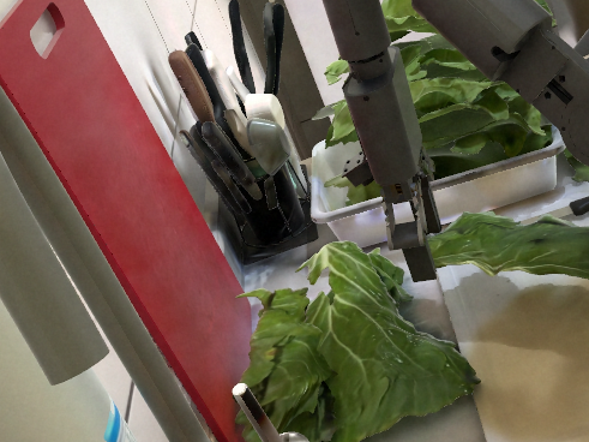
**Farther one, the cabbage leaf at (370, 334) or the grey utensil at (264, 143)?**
grey utensil

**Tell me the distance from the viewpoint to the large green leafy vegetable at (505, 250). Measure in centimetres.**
83.3

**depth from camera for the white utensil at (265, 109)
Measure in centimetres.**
112.6

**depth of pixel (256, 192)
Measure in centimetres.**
112.4

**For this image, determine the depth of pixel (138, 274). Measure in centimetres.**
73.0

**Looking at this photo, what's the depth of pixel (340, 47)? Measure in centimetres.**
77.2

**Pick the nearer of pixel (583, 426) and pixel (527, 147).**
pixel (583, 426)

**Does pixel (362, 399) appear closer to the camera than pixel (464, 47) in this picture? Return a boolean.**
False

